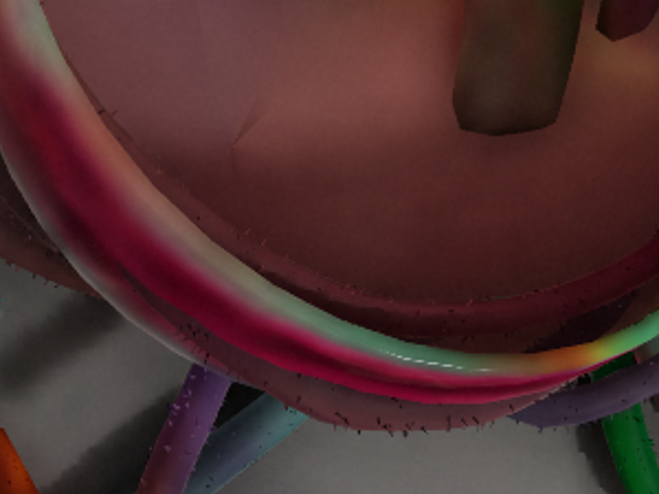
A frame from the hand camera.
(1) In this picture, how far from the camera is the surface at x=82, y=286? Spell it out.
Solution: one hundred ninety-seven millimetres
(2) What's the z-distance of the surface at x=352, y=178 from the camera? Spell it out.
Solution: two hundred sixteen millimetres
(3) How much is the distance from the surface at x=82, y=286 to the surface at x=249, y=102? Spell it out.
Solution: thirty-five millimetres
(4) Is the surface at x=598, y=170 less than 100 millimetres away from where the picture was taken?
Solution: no
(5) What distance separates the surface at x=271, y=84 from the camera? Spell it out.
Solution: two hundred fifteen millimetres
